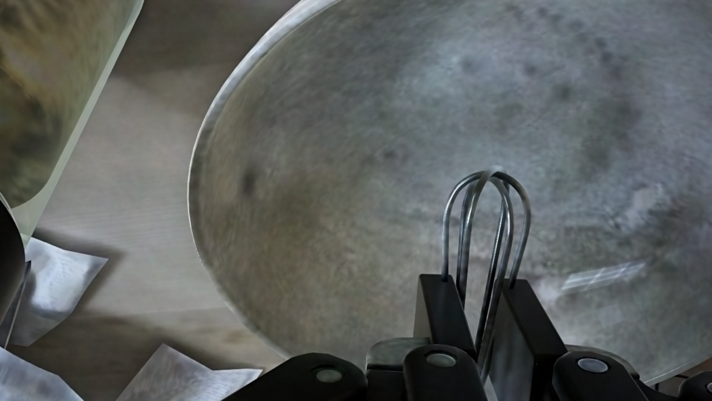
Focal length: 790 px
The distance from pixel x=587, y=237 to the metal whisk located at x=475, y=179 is 84 millimeters.
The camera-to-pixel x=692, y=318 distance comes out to 208 millimeters.
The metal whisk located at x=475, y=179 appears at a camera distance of 155 millimeters.
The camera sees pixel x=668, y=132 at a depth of 201 millimeters.
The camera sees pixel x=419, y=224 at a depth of 232 millimeters.
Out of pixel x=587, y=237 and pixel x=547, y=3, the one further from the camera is pixel x=587, y=237.
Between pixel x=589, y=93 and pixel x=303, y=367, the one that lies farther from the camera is pixel x=589, y=93.
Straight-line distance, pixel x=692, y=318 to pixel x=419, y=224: 78 millimeters.
